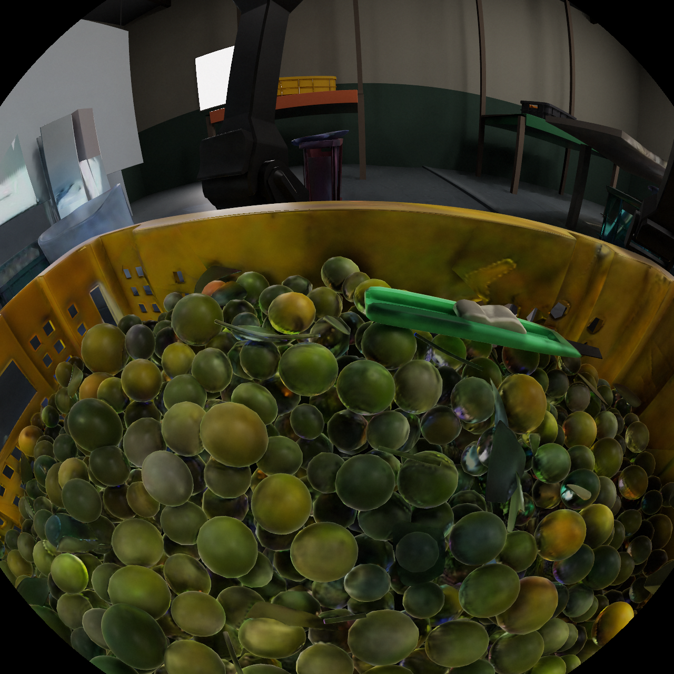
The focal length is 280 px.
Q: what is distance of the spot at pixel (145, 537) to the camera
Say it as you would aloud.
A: Three inches.
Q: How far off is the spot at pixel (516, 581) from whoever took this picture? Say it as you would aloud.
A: Two inches.
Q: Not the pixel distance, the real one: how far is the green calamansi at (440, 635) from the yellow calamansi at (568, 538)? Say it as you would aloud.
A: Two inches.
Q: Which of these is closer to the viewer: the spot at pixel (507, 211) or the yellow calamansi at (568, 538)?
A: The yellow calamansi at (568, 538).
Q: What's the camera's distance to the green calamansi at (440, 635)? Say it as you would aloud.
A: Two inches.
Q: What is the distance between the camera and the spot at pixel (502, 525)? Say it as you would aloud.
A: Three inches.
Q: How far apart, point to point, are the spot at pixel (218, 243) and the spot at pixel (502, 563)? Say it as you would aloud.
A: Nine inches.
